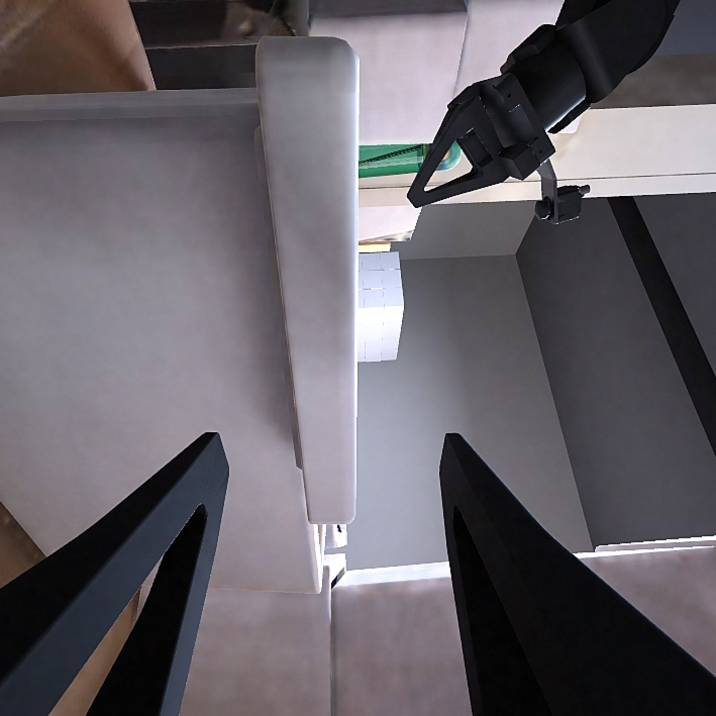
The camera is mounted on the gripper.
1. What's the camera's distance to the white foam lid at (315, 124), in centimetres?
Looks like 7 cm.
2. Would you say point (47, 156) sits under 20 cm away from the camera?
Yes
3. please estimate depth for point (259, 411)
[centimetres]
16 cm or so.
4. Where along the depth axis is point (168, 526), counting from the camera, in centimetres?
Close to 7 cm.
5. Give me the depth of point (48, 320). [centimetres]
Approximately 14 cm.
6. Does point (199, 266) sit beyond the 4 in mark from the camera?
Yes
